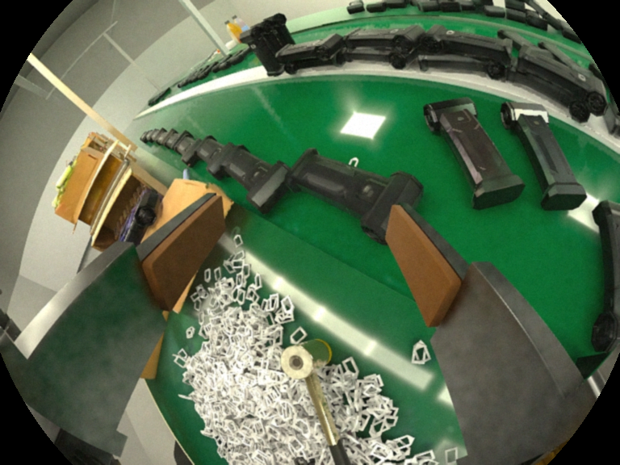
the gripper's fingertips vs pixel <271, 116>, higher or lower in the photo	lower
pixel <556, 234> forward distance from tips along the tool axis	5.1 centimetres
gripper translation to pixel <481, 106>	25.4 centimetres right; 9.2 centimetres up; 22.6 centimetres forward
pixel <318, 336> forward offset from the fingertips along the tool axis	5.2 centimetres
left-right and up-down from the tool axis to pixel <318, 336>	0.8 centimetres right; 14.2 centimetres down
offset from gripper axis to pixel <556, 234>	26.0 centimetres right; 3.2 centimetres down
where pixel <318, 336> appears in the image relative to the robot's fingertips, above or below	below
